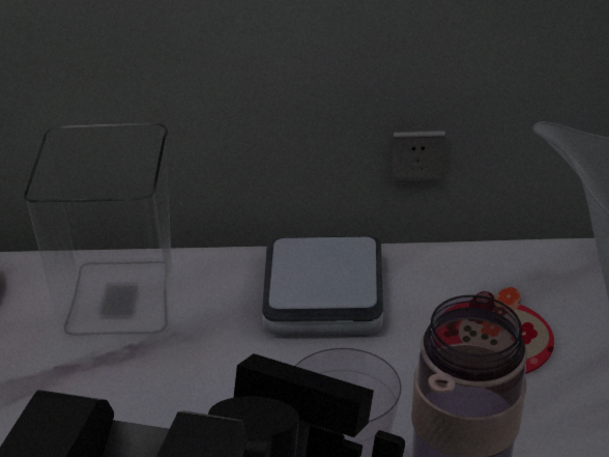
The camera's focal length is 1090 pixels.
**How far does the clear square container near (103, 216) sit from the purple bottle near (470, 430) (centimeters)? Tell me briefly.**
Best guess: 40.0 centimeters.

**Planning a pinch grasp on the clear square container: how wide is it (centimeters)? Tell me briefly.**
Looks like 13.6 centimeters.

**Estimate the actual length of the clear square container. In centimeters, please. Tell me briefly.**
About 21.3 centimeters.

